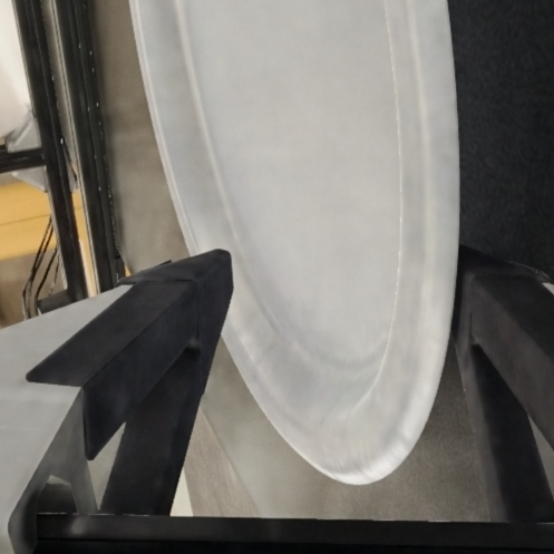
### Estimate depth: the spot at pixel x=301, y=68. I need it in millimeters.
Somewhere near 231mm.

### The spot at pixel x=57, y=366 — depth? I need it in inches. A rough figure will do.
Depth: 4in.

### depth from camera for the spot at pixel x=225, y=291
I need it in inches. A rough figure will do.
I'd estimate 6in.

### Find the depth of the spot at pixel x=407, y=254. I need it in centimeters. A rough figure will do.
It's 15cm away.

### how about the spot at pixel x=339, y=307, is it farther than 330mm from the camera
nope

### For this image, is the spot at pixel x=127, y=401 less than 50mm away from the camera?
nope

